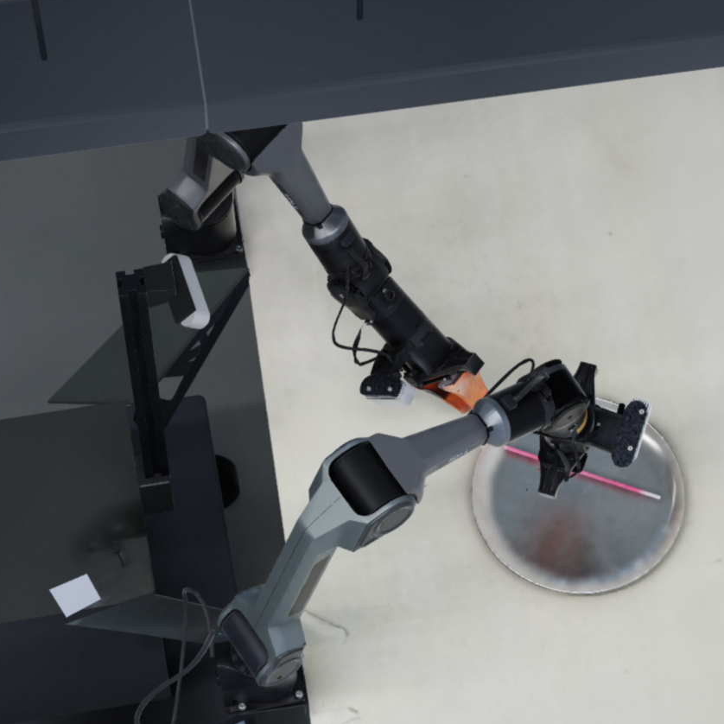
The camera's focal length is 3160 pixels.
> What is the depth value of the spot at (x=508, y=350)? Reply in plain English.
I'd estimate 3.93 metres.
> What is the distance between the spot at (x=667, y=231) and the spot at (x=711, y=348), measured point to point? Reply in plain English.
Just about 0.17 metres.
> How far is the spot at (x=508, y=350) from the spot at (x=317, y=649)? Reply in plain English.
0.46 metres or so.
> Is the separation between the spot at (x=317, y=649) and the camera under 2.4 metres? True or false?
false
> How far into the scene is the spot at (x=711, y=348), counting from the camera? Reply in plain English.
Looks like 3.93 metres.
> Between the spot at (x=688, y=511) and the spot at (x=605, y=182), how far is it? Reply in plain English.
It's about 0.46 metres.
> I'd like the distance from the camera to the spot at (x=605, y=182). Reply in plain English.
It's roughly 4.03 metres from the lens.
